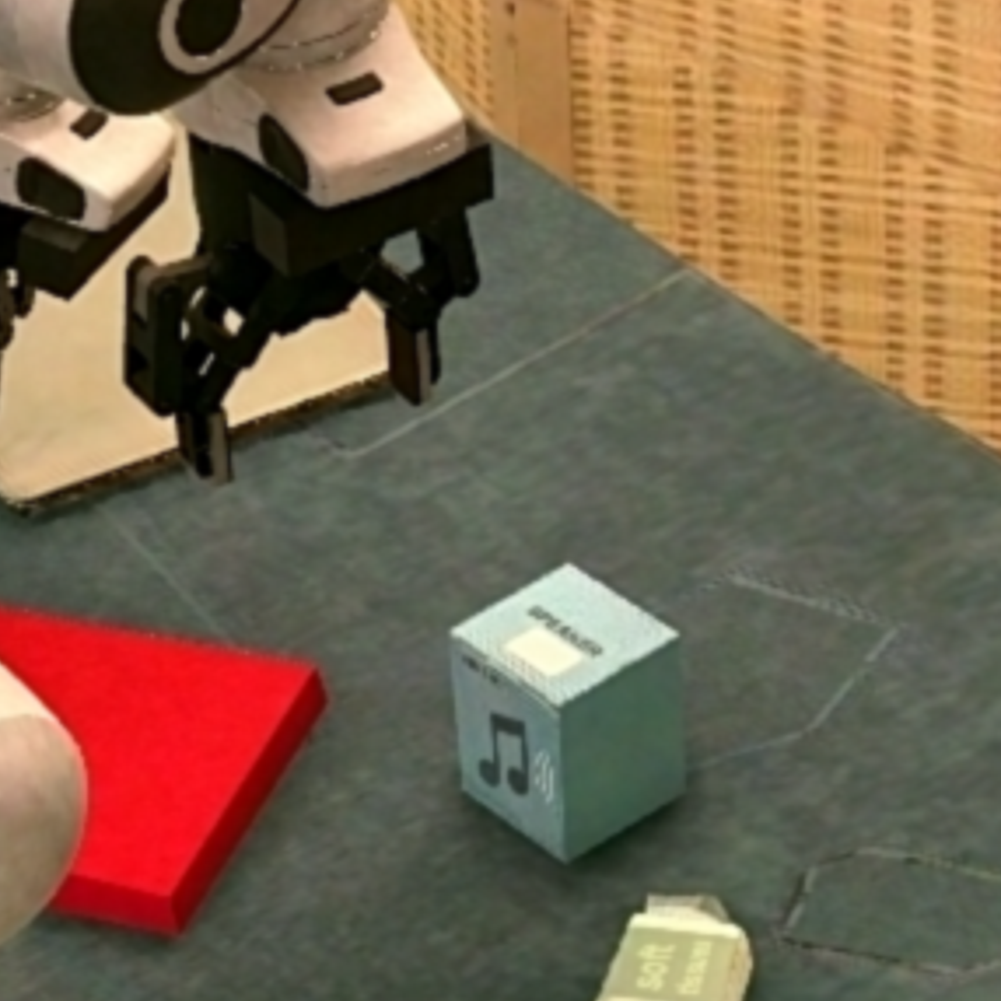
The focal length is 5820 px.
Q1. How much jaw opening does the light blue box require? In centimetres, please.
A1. 10

